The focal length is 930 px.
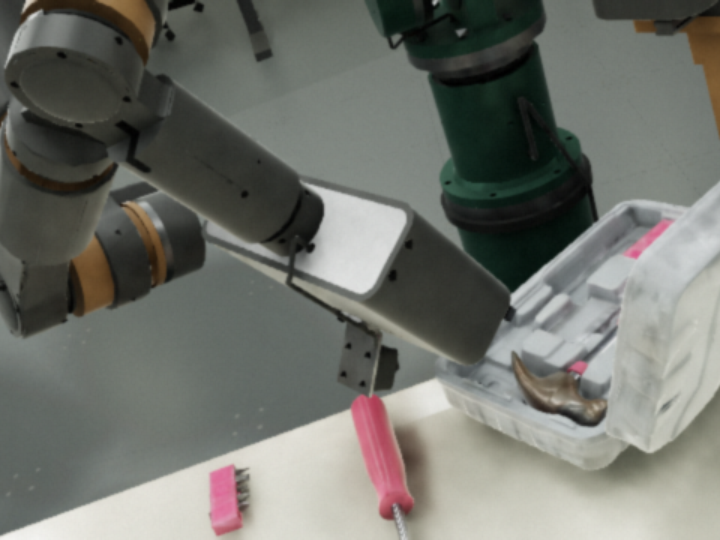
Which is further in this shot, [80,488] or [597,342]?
[80,488]

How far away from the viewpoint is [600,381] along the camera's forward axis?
19.18 inches

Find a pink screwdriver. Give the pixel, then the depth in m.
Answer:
(393,492), 0.491 m

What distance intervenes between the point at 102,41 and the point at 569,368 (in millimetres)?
302

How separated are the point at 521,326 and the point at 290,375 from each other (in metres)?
1.390

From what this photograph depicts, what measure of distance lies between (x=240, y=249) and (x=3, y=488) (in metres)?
1.655

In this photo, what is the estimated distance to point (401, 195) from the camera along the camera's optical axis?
2.406 meters

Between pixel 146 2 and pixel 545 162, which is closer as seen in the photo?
pixel 146 2

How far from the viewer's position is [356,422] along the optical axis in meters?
0.545

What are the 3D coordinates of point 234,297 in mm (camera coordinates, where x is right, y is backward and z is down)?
(-304, -2245, 67)

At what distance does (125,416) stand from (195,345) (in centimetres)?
23.8

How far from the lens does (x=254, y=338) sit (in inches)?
81.59

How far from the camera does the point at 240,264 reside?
2.372 m

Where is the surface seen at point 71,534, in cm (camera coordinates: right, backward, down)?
(-18.0, -57.2, 16.5)

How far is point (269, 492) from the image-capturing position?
54.9 cm

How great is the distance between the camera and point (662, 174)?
210.2 cm

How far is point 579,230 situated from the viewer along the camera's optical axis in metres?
0.880

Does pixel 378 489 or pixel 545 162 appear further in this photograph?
pixel 545 162
